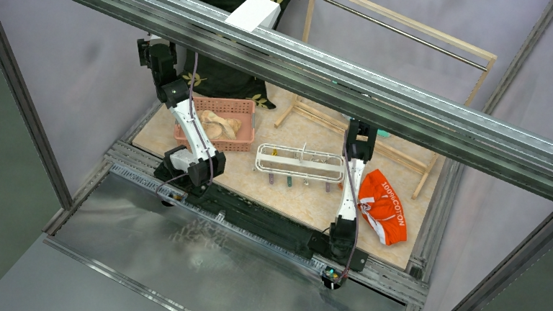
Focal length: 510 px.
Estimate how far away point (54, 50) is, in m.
1.408
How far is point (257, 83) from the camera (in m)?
2.048
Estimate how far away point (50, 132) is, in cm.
154.7
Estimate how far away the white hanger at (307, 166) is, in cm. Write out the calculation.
Real span: about 32.5 cm
Edge pixels: (255, 159), (344, 171)
Span in the image = sqrt((344 - 255)^2 + (171 - 159)^2) = 90 px
Depth = focal length * real span / span in the image = 510 * 32.5 / 90 = 184.2 cm
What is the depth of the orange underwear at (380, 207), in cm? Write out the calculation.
Real span: about 25.8 cm
Edge pixels: (363, 179), (401, 241)
Span in the image = sqrt((401 - 363)^2 + (241 - 179)^2) = 73 px
Depth = focal length * real span / span in the image = 510 * 25.8 / 73 = 180.2 cm
